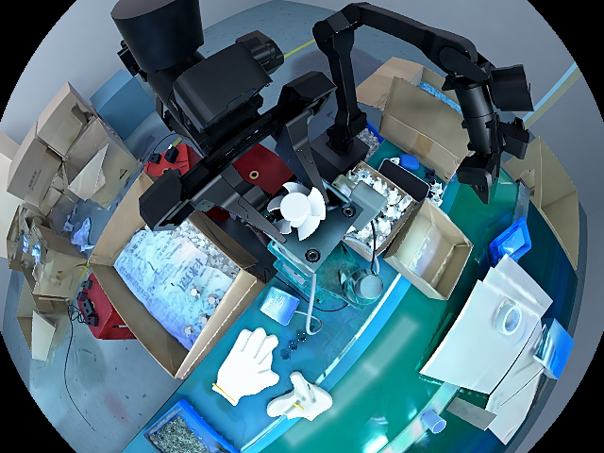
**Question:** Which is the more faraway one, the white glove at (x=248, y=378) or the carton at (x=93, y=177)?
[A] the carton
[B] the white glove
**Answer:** [A]

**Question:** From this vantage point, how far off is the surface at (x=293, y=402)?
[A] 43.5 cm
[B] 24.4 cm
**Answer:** [A]

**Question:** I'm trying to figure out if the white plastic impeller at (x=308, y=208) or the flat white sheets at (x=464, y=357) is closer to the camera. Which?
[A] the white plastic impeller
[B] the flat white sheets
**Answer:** [A]

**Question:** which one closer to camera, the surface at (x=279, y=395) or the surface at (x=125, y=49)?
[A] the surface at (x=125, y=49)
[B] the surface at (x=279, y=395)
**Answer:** [A]

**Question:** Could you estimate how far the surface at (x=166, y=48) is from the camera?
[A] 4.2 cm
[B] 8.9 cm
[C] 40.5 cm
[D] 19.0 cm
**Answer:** [B]

